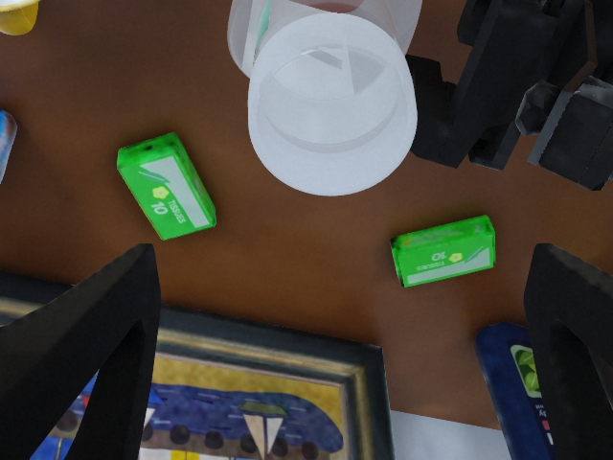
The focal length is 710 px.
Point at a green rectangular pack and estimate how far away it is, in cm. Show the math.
Position in the image: (163, 162)
Edge pixels: (138, 202), (196, 172)
Apparent size = √((196 - 138)² + (202 - 172)²) = 65 px
Actual size ≈ 4.7 cm
Depth = focal length · actual size / apparent size = 710 · 4.7 / 65 = 51.3 cm
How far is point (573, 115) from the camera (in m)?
0.21
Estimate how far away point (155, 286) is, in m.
0.13
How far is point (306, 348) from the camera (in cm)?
67.0
